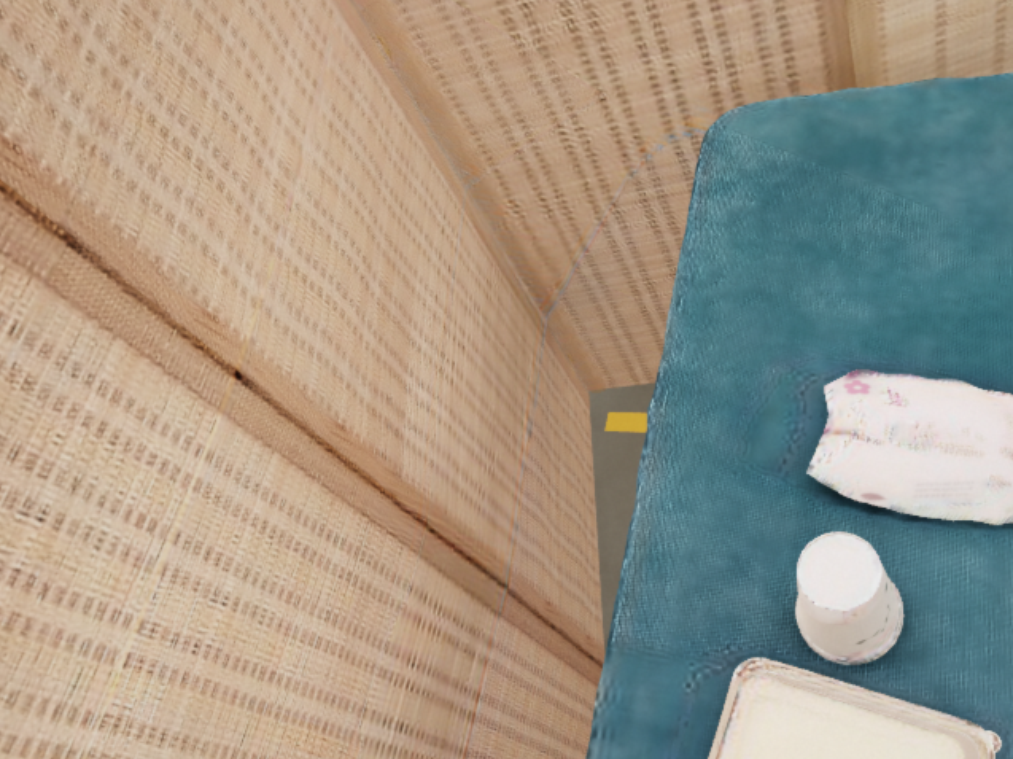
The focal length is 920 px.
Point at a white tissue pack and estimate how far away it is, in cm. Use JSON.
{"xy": [1007, 436], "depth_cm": 63.9}
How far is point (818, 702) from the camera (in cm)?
58.1
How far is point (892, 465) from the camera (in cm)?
65.4
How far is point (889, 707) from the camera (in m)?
0.61
